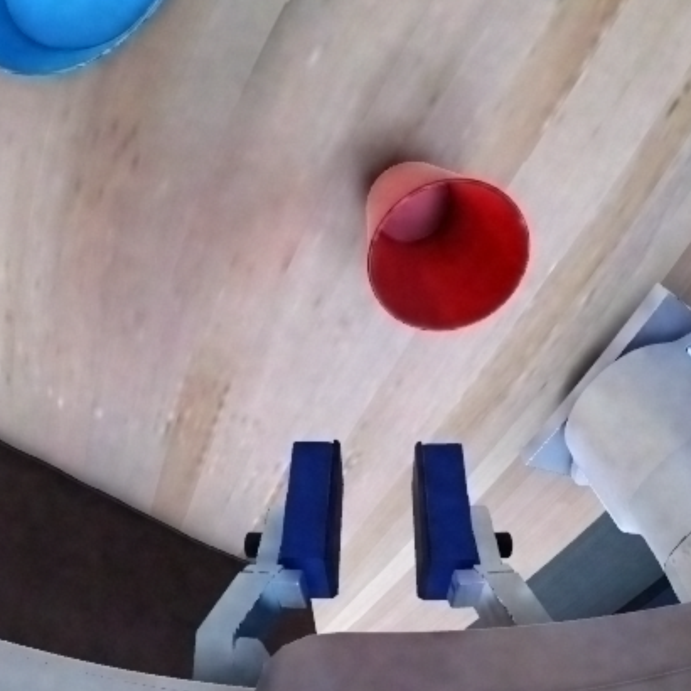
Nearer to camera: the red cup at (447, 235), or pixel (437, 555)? Pixel (437, 555).
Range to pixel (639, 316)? 35.0 cm.
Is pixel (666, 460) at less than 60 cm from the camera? Yes.
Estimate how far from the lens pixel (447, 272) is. 27.2 cm.
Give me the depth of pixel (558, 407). 40.7 cm.
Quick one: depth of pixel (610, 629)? 5.2 cm.
